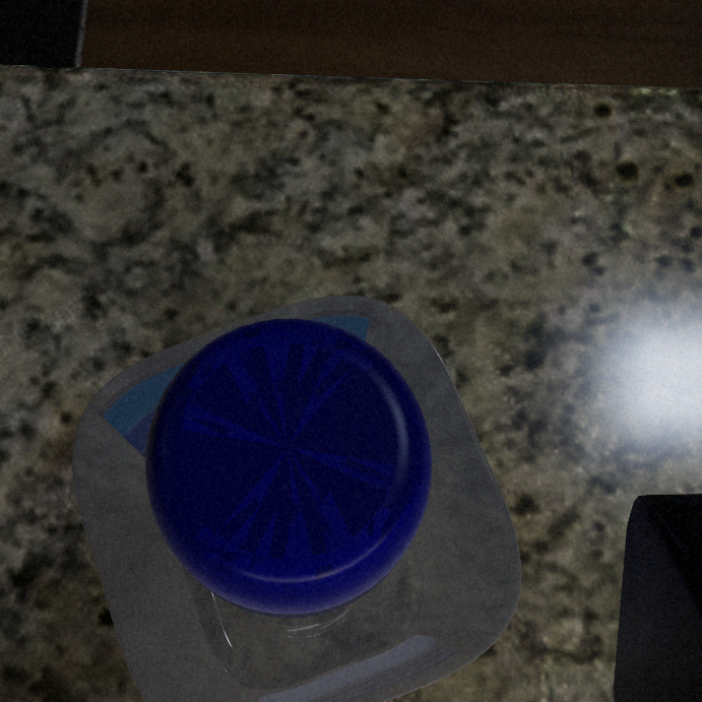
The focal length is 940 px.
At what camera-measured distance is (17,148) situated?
0.972 ft

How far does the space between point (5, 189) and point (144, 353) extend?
0.235 feet

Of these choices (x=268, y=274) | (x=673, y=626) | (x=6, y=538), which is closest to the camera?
(x=673, y=626)

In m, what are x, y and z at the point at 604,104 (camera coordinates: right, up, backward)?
(0.083, 0.081, -0.310)

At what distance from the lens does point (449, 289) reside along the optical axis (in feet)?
0.953

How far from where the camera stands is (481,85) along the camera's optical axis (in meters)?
0.311

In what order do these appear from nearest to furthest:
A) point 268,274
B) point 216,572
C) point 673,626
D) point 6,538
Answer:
point 673,626, point 216,572, point 6,538, point 268,274

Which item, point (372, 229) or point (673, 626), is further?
point (372, 229)

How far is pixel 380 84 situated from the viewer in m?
0.309

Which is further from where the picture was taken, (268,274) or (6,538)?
(268,274)

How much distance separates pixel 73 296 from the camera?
284 mm

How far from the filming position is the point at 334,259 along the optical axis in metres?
0.291

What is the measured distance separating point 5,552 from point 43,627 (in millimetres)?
24

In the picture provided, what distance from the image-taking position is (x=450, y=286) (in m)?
0.291

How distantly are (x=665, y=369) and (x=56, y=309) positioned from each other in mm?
185

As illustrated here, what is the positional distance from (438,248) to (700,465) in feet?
0.327

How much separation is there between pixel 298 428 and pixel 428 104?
0.768 feet

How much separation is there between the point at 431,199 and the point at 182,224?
0.079m

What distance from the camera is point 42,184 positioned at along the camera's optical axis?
293mm

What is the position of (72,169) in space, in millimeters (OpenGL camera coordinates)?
(-89, 58, -295)

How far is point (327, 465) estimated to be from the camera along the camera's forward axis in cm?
9.2

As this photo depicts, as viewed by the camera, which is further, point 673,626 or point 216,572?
point 216,572

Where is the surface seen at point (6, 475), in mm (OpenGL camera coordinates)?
(-100, -36, -268)
